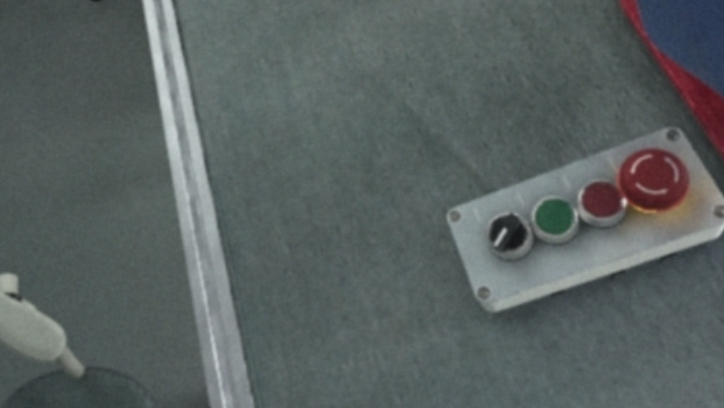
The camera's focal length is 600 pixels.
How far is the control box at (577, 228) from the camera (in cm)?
36.1
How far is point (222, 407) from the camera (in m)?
0.500
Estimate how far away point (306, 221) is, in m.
0.531
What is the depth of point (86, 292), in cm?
150.8
